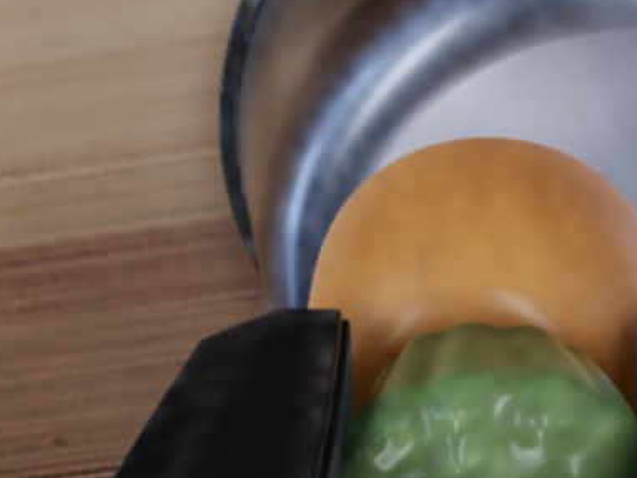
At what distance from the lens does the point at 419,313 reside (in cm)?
13.9

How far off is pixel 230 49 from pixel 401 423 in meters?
0.120

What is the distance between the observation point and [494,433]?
0.123 metres

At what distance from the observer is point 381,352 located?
141 mm

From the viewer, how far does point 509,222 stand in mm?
141

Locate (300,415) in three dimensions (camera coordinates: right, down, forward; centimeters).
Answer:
(-0.2, 1.4, 12.5)

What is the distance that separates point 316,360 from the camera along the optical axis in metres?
0.132

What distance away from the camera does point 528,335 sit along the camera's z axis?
0.134 metres

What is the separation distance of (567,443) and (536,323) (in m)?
0.017

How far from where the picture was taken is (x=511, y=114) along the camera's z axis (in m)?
0.185

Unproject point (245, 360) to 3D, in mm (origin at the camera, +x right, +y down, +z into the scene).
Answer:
(-6, 10, 133)

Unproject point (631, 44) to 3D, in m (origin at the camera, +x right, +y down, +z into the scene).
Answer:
(0.037, -0.023, 0.179)

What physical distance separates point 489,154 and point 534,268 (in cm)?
1.7

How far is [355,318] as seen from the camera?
0.143 metres

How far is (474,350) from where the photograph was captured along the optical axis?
0.130 meters

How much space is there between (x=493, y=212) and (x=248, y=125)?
0.287ft
